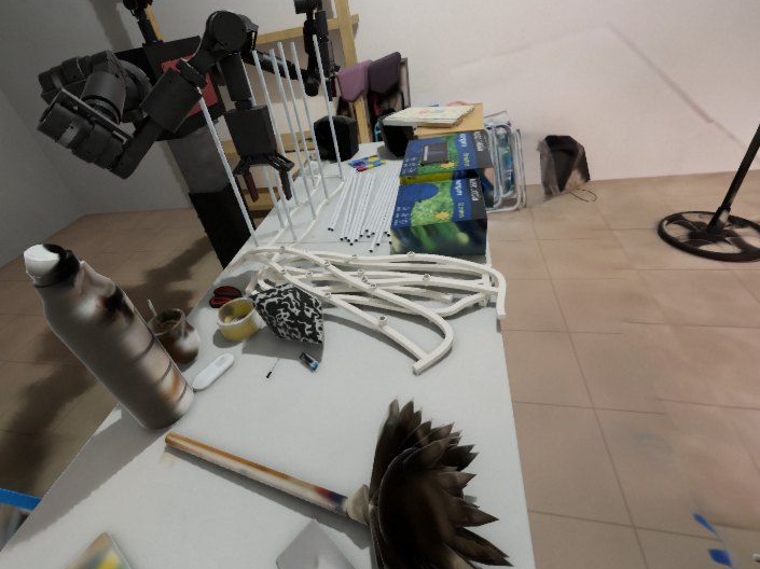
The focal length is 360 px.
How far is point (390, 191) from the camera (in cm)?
126.4
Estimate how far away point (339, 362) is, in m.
0.71
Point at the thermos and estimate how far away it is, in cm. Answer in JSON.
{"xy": [166, 391], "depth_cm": 62.7}
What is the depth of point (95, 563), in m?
0.48
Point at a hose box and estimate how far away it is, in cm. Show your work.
Location: (439, 209)
Opposite edges: (391, 220), (486, 215)
Size in pixels = √((486 - 391)² + (220 - 215)²) = 95 px
Physical size ≈ 23.1 cm
Distance from the camera = focal length · physical size / size in pixels = 360 · 23.1 / 95 = 87.5 cm
